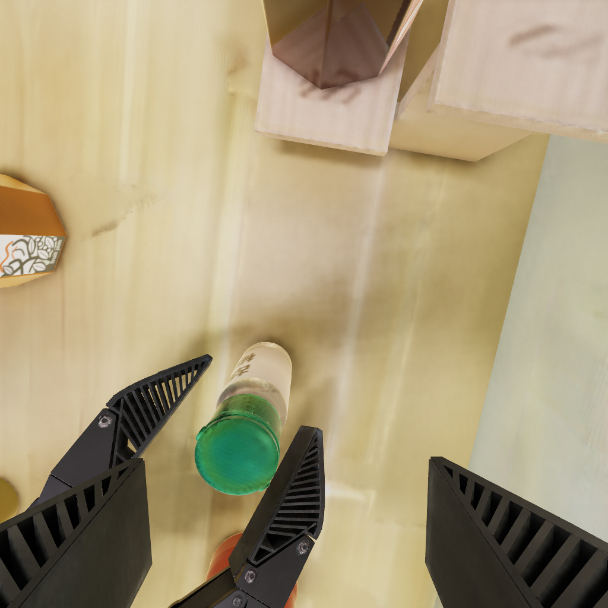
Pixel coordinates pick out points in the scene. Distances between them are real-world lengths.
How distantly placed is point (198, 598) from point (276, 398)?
9.2 centimetres

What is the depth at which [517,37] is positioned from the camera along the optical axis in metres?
0.105

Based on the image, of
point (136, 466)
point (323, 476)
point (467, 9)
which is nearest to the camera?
point (136, 466)

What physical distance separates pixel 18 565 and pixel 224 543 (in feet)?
0.820

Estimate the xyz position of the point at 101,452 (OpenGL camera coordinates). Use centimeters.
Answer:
(-8.4, -6.2, -14.1)

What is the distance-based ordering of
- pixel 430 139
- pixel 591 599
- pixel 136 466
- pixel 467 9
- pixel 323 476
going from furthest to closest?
pixel 430 139, pixel 323 476, pixel 467 9, pixel 136 466, pixel 591 599

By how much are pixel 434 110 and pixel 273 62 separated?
8.9 centimetres

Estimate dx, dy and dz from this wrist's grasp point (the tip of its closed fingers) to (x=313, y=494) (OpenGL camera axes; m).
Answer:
(0.008, -0.044, -0.077)

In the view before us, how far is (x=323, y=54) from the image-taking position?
5.14 inches

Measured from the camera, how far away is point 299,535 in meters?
0.156

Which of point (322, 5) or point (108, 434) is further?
point (108, 434)

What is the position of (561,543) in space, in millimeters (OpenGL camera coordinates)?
(42, -39, -55)

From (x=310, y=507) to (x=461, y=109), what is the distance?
0.579 ft

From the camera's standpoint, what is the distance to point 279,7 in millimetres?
120

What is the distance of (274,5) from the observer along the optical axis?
12.0 centimetres

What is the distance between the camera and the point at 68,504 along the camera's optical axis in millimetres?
63

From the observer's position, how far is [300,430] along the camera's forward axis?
18.9 centimetres

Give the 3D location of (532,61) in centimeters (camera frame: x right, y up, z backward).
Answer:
(7.2, 7.6, -10.6)

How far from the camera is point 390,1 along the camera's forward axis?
107mm

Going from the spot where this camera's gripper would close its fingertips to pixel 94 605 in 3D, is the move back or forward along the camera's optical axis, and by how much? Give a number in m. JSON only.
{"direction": "back", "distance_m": 0.026}

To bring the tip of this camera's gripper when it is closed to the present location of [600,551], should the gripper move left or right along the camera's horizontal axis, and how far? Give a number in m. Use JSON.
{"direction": "right", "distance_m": 0.048}

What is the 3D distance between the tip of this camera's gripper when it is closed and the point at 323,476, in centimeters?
9.0

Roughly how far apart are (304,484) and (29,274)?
204 millimetres

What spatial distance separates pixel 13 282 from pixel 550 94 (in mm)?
286

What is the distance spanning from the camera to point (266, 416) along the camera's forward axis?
0.479 ft

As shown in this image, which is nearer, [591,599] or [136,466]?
[591,599]

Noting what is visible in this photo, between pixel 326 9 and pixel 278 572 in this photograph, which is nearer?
pixel 326 9
